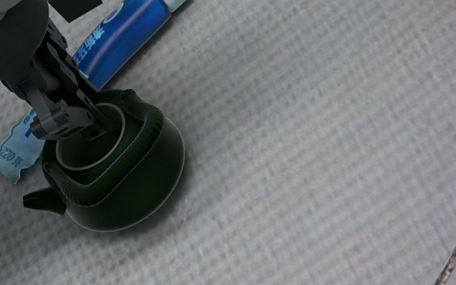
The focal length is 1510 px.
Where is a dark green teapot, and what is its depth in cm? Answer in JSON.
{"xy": [139, 142], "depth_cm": 98.1}
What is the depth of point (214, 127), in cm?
108.0
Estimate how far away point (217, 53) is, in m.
1.119
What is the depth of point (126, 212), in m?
1.036
